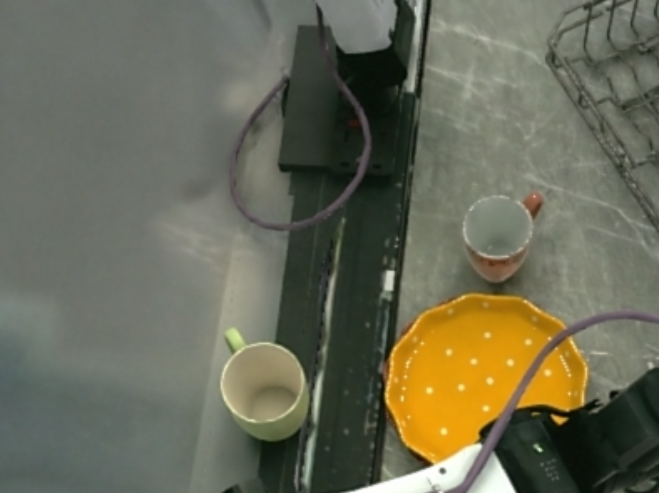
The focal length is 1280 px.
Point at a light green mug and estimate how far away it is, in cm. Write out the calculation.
Position in the image: (265, 405)
Opposite edges: (261, 439), (268, 342)
Apparent size = sqrt((268 - 261)**2 + (439 - 342)**2) = 97 px
Real size ~ 9.7 cm
Distance = focal length * real size / apparent size = 1280 * 9.7 / 97 = 128.0 cm
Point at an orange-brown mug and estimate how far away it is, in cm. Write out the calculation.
Position in the image: (490, 248)
Opposite edges: (483, 277), (507, 197)
Apparent size = sqrt((507 - 483)**2 + (277 - 197)**2) = 84 px
Real size ~ 8.5 cm
Distance = focal length * real size / apparent size = 1280 * 8.5 / 84 = 129.5 cm
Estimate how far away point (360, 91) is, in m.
1.345
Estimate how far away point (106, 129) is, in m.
1.504
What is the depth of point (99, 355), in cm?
139.6
